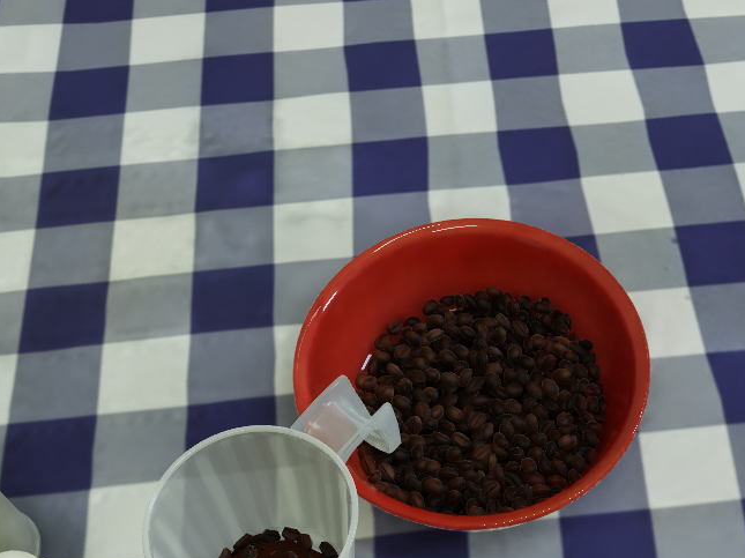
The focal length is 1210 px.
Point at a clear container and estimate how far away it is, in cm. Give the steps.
Pixel: (284, 490)
Edge pixels: (161, 478), (354, 536)
Size in pixels = √((354 - 161)² + (536 - 478)²) = 202 px
True size ≈ 8.3 cm
Depth = focal length × true size / size in pixels = 1210 × 8.3 / 202 = 49.7 cm
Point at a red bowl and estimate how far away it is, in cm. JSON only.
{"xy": [580, 290], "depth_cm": 59.1}
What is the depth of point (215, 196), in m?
0.678
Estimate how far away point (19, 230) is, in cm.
66.3
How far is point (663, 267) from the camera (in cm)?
65.1
